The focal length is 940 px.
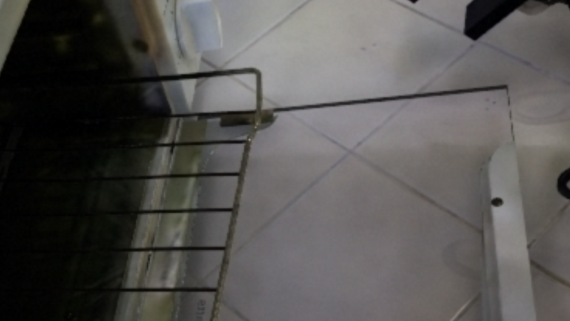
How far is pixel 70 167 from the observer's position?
0.493 metres

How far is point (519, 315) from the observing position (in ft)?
1.280

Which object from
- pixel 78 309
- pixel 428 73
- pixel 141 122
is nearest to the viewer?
pixel 78 309

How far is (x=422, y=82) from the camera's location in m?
0.546

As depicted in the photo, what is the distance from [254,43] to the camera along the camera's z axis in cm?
59.3

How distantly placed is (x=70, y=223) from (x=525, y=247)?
0.716ft

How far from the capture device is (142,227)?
1.499ft

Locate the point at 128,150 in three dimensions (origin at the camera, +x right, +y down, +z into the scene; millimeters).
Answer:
(-82, -5, 495)

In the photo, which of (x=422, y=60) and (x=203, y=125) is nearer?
(x=203, y=125)

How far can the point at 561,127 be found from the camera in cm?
50.6

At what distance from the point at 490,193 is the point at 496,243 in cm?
2.9

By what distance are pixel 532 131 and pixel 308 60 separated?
5.62 inches

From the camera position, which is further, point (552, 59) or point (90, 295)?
point (552, 59)

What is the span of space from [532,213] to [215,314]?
0.183 meters

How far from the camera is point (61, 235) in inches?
18.21

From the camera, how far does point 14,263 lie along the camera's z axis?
0.455 meters

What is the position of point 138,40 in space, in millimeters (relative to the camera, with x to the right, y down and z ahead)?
(-74, -60, 472)
